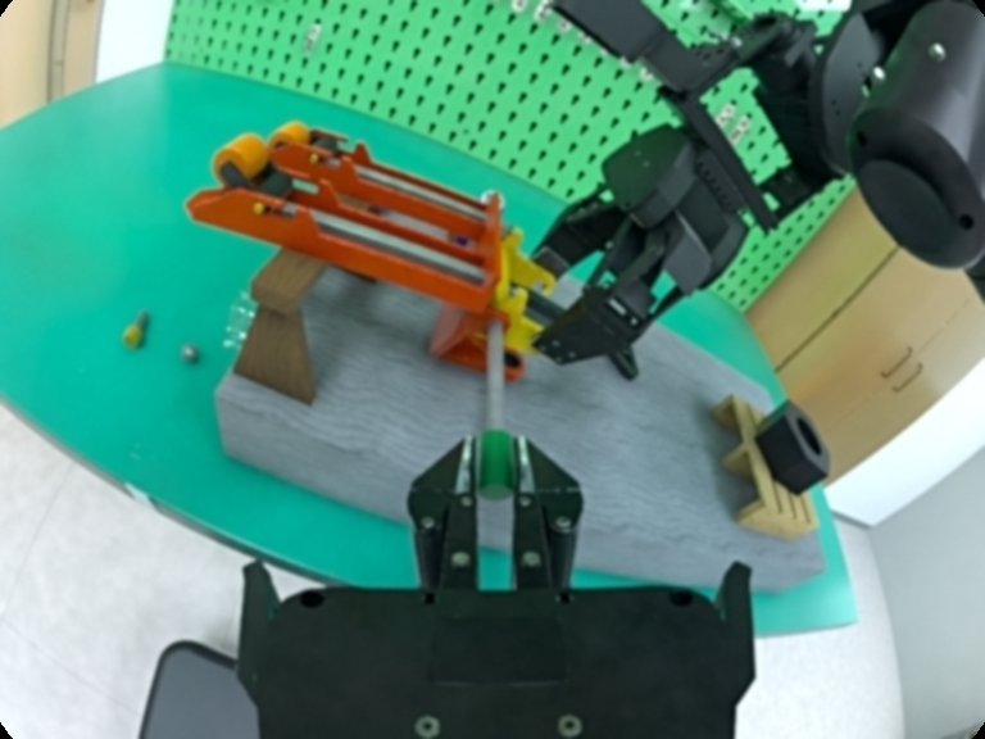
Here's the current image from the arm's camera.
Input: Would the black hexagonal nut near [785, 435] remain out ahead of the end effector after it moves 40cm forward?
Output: No
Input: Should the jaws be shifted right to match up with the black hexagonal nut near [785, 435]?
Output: Yes
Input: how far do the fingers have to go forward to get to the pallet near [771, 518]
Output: Roughly 11.8cm
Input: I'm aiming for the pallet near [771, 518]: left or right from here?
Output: Right
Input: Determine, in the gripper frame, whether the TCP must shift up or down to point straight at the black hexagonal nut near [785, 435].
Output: Down
